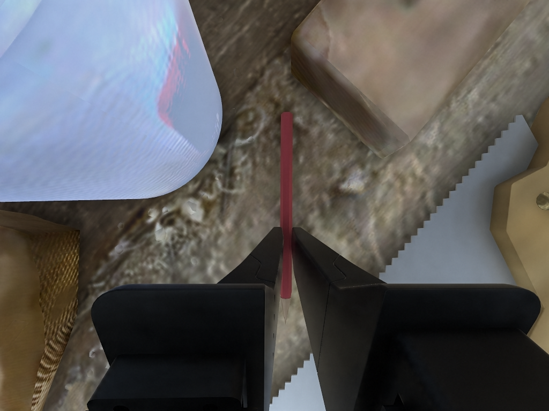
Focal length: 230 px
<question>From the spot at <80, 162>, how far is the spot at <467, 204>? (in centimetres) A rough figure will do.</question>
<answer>approximately 15 cm</answer>
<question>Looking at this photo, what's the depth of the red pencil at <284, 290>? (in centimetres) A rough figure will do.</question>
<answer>approximately 11 cm</answer>
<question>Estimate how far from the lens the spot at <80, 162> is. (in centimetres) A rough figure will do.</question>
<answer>approximately 6 cm</answer>
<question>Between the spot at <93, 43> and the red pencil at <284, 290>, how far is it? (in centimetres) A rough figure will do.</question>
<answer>approximately 11 cm</answer>
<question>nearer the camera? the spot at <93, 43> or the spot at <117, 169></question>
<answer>the spot at <93, 43></answer>
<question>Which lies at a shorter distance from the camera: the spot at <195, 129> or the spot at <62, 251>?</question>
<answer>the spot at <195, 129></answer>
